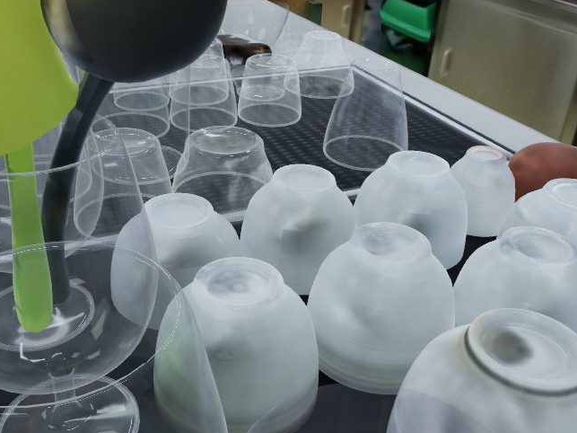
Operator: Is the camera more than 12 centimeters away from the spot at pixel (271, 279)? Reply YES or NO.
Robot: YES
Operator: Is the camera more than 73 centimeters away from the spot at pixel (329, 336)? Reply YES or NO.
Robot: NO
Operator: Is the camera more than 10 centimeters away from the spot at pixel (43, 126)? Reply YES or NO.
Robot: YES
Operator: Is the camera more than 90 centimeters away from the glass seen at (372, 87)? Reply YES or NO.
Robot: NO
